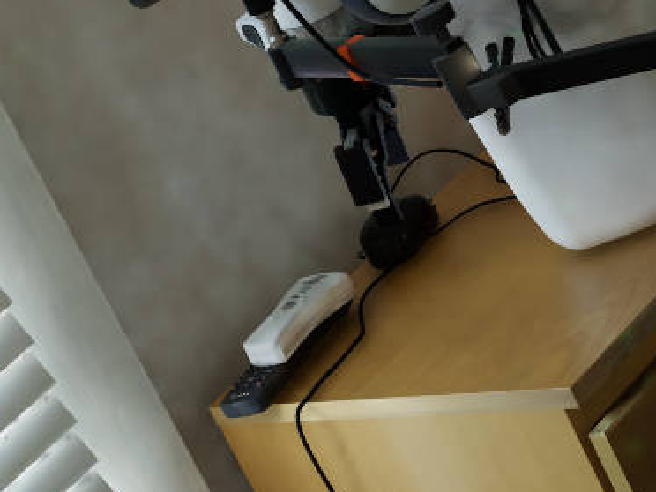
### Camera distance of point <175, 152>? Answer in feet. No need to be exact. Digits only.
9

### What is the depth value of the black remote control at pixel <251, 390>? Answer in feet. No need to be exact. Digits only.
9

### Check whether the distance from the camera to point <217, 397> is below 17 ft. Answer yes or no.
Yes.

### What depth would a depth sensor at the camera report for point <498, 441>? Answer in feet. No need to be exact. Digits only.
8

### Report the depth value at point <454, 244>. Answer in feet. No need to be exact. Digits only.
9

